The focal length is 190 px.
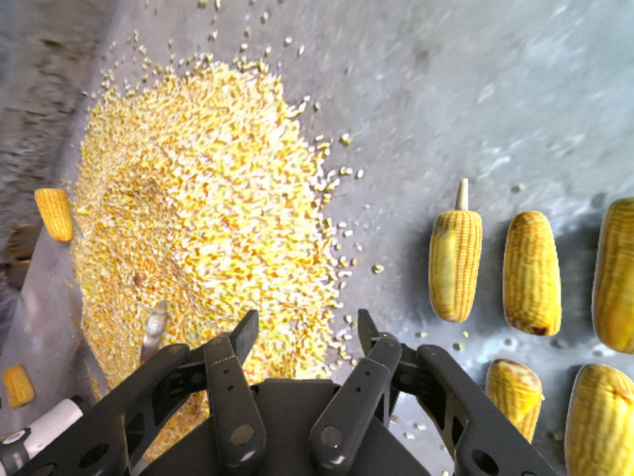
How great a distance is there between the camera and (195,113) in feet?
1.225

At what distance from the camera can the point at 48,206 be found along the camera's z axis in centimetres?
54.9

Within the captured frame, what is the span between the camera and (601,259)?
0.239 meters

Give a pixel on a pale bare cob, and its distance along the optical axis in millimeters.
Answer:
[149,346], 401 millimeters

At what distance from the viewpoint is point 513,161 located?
10.78 inches

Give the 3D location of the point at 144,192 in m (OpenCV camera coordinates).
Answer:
(-0.364, -0.095, 0.402)

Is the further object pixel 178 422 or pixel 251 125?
pixel 178 422

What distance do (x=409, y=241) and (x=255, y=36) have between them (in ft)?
1.558

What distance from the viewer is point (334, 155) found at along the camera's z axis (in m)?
0.341

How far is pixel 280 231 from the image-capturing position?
0.357 metres

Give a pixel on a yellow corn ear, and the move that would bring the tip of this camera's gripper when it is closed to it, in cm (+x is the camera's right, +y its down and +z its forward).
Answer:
(448, 234), offset (18.6, -6.7, 10.2)

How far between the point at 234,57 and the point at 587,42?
1.753 ft

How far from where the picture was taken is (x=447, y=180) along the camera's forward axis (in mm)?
298

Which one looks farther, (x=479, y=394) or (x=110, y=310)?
(x=110, y=310)

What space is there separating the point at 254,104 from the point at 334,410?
44.7 centimetres

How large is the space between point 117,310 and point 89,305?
0.347ft

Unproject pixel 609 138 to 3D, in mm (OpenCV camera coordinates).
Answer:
(375, -128, 244)

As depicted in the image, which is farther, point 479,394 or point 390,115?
point 390,115

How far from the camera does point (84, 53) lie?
467mm
